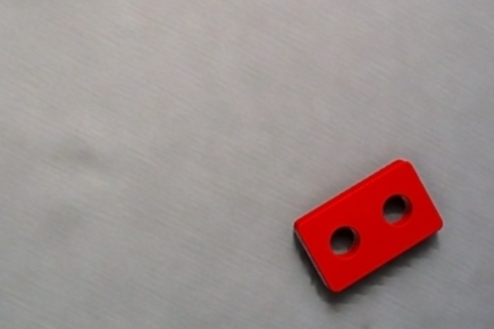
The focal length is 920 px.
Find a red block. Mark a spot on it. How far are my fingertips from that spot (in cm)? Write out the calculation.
Where the fingertips would meet: at (263, 43), depth ≈ 11.1 cm
Red block: at (381, 239), depth ≈ 29.3 cm
Ahead = object depth − fingertip depth = 29.3 − 11.1 = 18.2 cm
Right of the fingertips ≈ 4.8 cm
Down from the fingertips ≈ 5.8 cm
Straight-line distance = √(ahead² + right² + down²) = √(18.2² + 4.8² + 5.8²) = 19.7 cm
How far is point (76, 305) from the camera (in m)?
0.287
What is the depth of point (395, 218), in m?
0.301
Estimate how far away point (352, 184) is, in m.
0.299
